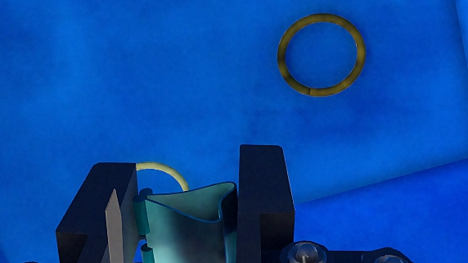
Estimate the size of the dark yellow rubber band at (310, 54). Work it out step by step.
True size ≈ 2.0 cm
Edge pixels: (277, 54), (365, 54)
Size in the image = 365 − 277 = 88 px
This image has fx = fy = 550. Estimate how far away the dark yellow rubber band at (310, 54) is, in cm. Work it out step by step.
Distance = focal length × true size ÷ size in the image = 550 × 2.0 ÷ 88 = 12.5 cm
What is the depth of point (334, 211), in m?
0.14
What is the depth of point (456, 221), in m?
0.12
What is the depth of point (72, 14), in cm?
12.5
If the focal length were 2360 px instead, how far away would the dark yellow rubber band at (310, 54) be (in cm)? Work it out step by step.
Distance = focal length × true size ÷ size in the image = 2360 × 2.0 ÷ 88 = 53.6 cm
